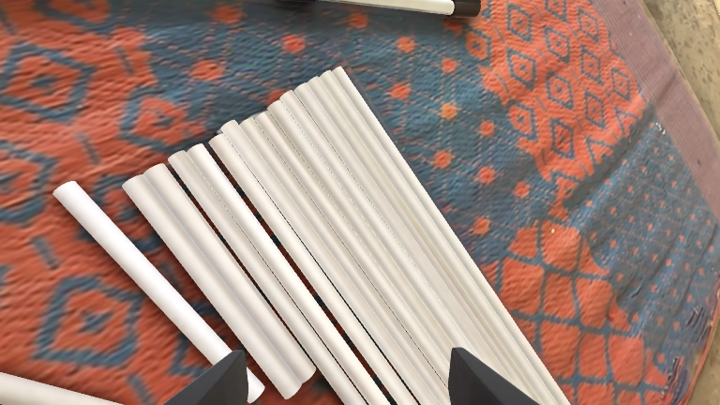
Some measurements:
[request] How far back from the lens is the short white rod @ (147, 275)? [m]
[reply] About 0.237 m.
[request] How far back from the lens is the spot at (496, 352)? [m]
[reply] About 0.346 m.
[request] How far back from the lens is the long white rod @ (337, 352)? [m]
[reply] About 0.280 m.
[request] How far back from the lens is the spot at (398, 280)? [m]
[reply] About 0.316 m.
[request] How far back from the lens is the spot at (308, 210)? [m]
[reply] About 0.295 m.
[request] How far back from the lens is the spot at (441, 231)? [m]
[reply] About 0.350 m.
